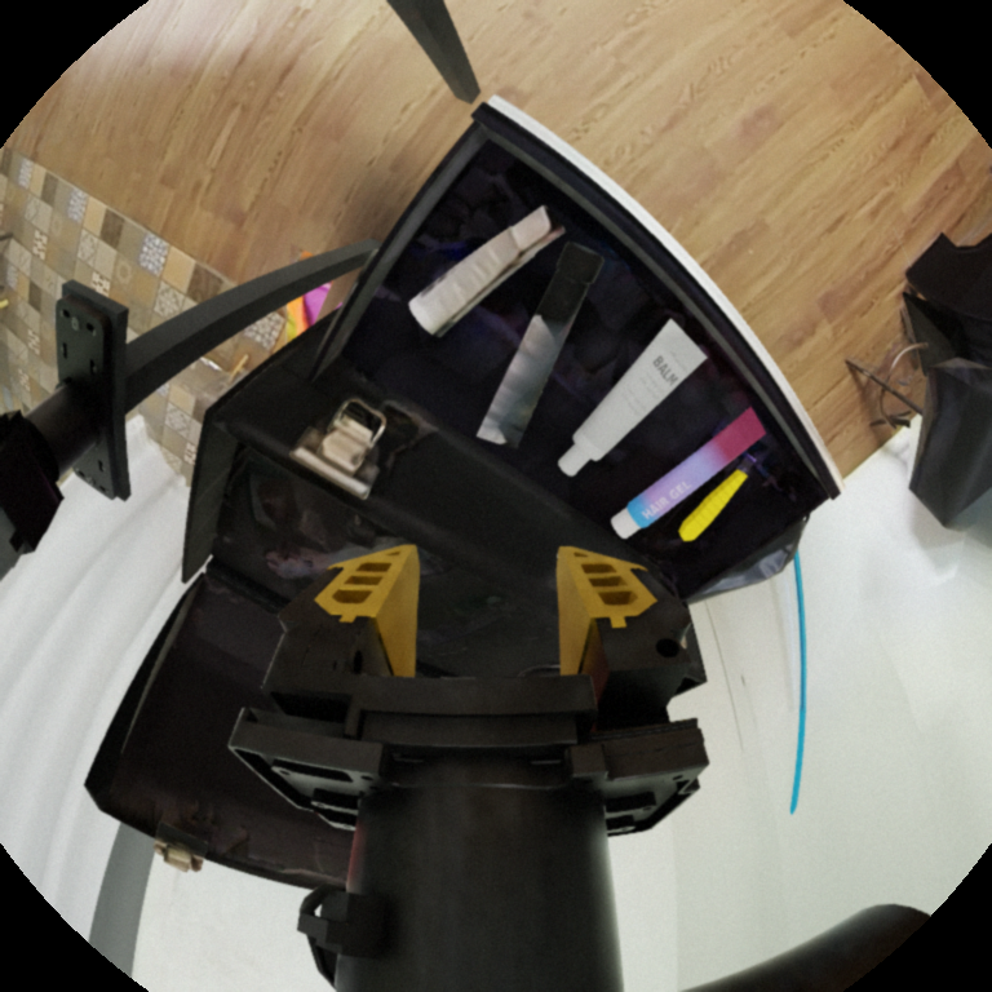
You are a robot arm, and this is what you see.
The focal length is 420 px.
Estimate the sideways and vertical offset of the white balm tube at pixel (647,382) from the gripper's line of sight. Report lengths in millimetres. Getting the TCP in line with the white balm tube at pixel (647,382) takes 112 millimeters to the right and 30 millimeters up.
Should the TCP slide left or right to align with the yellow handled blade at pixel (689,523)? In the photo, the yellow handled blade is found to the right of the gripper.
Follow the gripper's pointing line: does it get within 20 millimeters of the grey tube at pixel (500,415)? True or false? True.
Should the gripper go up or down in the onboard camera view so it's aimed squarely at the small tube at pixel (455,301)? In the gripper's camera frame, the direction toward the small tube at pixel (455,301) is up.
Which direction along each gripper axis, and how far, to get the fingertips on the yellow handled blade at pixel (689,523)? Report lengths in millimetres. Using the gripper's own axes, the move from the fingertips to the yellow handled blade at pixel (689,523) is 187 millimeters to the right, 108 millimeters down and 175 millimeters forward.
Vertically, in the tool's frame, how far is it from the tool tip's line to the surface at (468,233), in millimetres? According to the wrist camera, the surface at (468,233) sits relative to the claw's center line at 130 millimeters up.
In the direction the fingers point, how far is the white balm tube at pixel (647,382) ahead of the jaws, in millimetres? In the pointing direction, the distance still to close between the jaws and the white balm tube at pixel (647,382) is 156 millimeters.
